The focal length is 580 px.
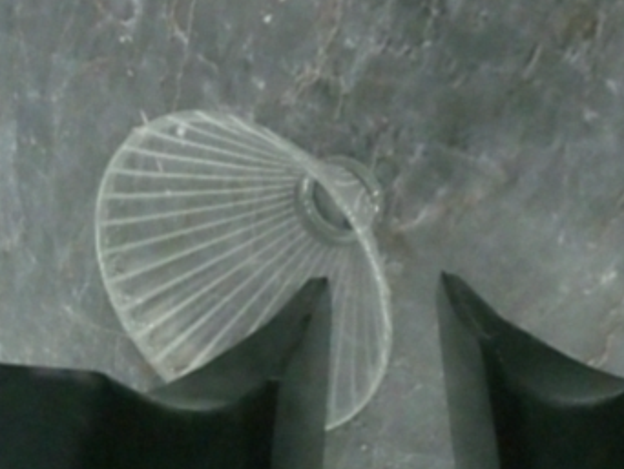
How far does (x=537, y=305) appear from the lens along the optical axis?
0.20m

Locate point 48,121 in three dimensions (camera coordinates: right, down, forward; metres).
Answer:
(-0.142, -0.058, 0.286)

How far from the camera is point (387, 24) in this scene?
0.611 ft

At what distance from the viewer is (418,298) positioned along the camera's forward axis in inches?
8.67

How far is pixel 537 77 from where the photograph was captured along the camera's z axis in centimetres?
17.0

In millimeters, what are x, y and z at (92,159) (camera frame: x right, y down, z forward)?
(-112, -36, 279)

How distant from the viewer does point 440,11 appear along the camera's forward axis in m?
0.18

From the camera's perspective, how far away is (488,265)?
0.662ft

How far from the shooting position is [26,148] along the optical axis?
11.98 inches

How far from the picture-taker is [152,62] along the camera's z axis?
23.9 cm

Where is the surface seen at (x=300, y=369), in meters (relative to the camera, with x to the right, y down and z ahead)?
(-0.002, 0.024, 0.101)

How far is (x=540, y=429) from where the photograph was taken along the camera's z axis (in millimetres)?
61
